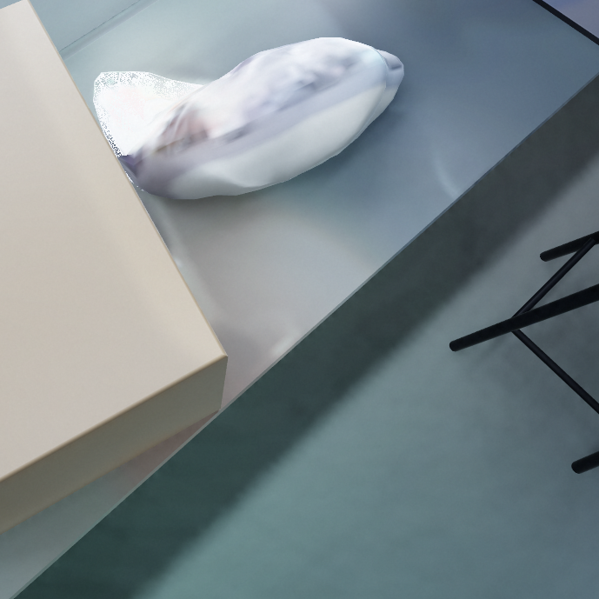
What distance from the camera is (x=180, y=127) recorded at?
405mm

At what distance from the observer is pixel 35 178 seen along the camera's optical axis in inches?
10.10

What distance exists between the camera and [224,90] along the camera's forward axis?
0.42 meters

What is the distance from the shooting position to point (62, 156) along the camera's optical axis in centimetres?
26.1

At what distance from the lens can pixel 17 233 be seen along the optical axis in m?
0.25

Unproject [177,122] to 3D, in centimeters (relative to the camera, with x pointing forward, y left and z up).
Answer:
(40.6, 8.3, 12.1)

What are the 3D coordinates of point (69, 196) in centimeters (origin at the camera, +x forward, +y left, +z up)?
(25.7, 10.0, 4.5)

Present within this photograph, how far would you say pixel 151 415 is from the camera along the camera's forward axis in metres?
0.28

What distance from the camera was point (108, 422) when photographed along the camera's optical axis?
23.6cm

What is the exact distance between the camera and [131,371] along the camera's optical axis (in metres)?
0.24

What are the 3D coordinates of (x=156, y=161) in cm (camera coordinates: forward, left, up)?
(41.5, 9.9, 9.6)

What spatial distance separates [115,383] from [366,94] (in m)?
0.26

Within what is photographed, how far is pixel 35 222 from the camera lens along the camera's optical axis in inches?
9.89
